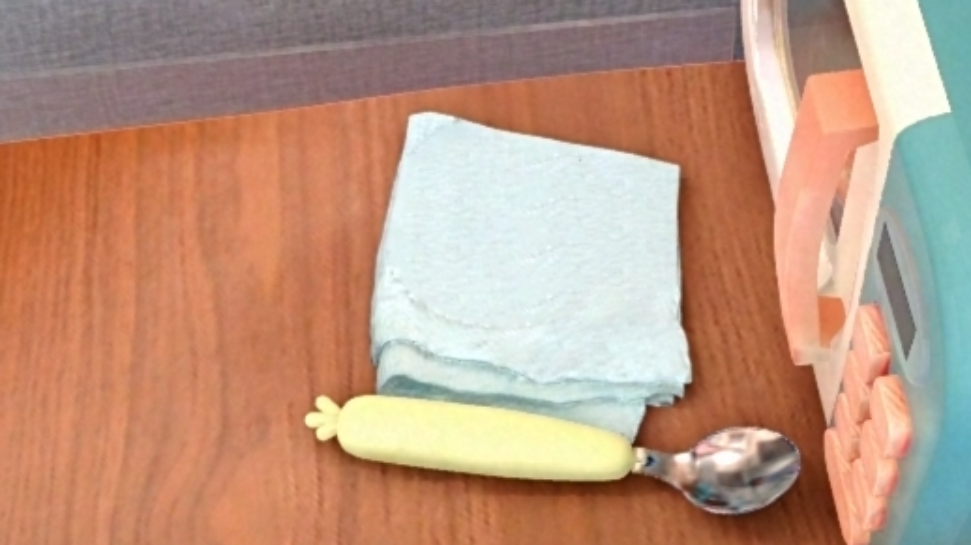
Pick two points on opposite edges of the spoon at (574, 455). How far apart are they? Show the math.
True size ≈ 14.9 cm
Edges: (317, 434), (798, 475)
Size in pixels = √((798 - 317)² + (475 - 434)²) = 483 px
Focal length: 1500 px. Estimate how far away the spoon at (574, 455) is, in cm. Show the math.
Depth = focal length × true size / size in pixels = 1500 × 14.9 / 483 = 46.3 cm
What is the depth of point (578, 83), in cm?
54.4
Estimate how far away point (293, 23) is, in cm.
59.7
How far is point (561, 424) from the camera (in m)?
0.461
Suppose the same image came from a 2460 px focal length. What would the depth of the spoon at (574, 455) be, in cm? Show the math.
Depth = focal length × true size / size in pixels = 2460 × 14.9 / 483 = 75.9 cm
